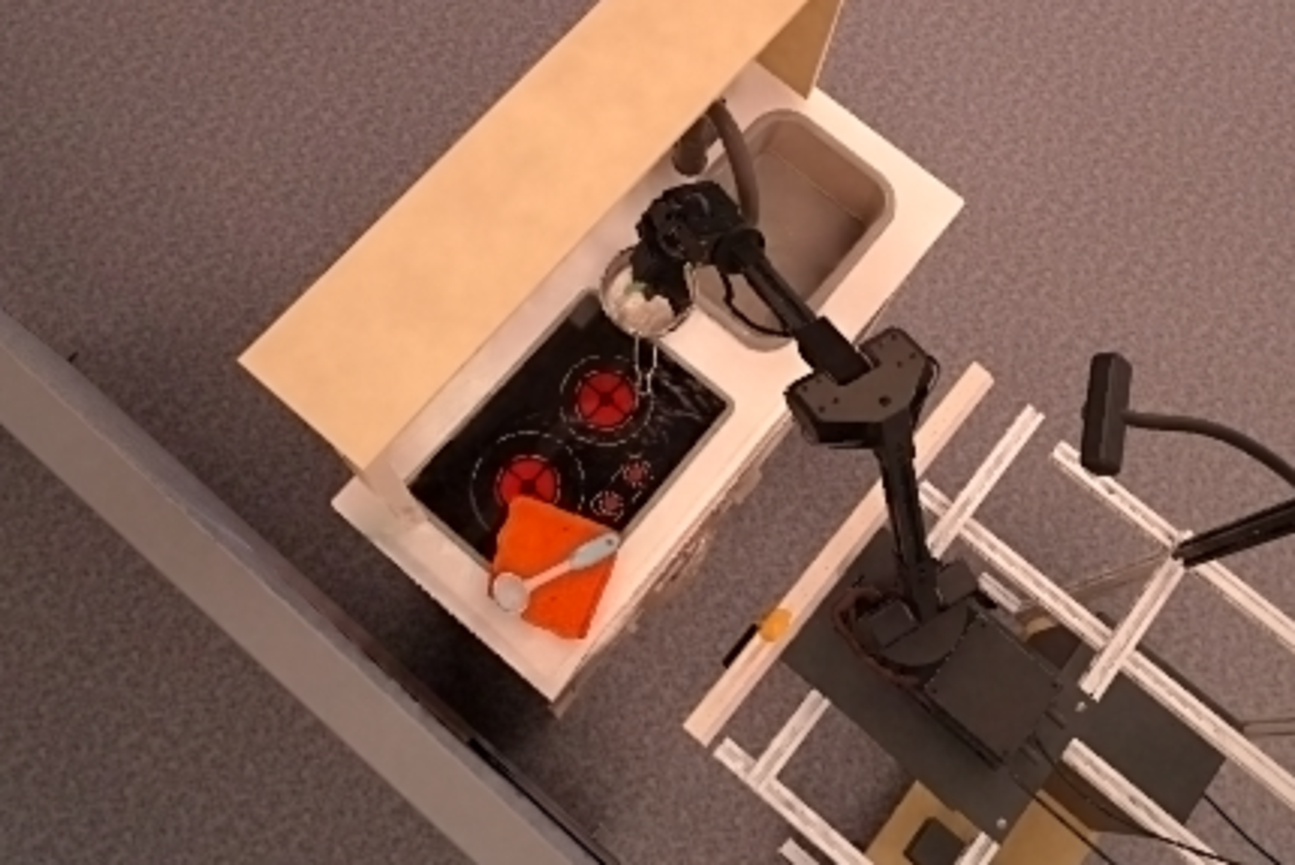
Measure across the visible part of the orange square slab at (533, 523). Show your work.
Actual span ~ 7.5 cm
Edge pixels: (520, 494), (554, 566)
Apparent span = sqrt((554 - 520)**2 + (566 - 494)**2) = 80 px
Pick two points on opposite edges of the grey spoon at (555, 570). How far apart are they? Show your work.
Actual span ~ 12.8 cm
Edge pixels: (494, 601), (618, 539)
Apparent span = sqrt((618 - 494)**2 + (601 - 539)**2) = 139 px
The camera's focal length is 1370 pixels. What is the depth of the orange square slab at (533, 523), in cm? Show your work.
Distance = focal length * actual span / apparent span = 1370 * 7.5 / 80 = 128.4 cm
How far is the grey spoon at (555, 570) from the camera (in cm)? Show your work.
Distance = focal length * actual span / apparent span = 1370 * 12.8 / 139 = 126.2 cm
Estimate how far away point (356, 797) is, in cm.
180.0
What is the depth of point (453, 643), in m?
1.875
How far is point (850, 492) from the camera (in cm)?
198.8
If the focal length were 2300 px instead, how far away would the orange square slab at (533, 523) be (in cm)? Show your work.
Distance = focal length * actual span / apparent span = 2300 * 7.5 / 80 = 215.6 cm
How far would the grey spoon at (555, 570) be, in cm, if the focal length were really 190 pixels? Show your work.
Distance = focal length * actual span / apparent span = 190 * 12.8 / 139 = 17.5 cm
